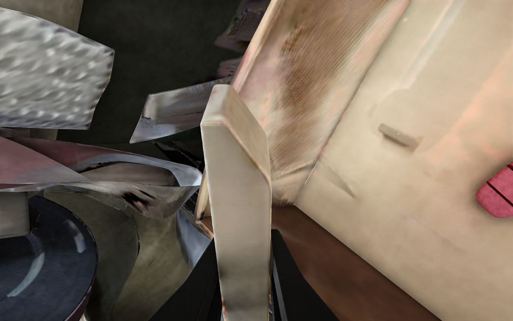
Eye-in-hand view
* **lateral move to align with the long twisted strip at (66,167):** Left 5.9in.
* **tool tip to the long twisted strip at (66,167) along axis:** 4.4in.
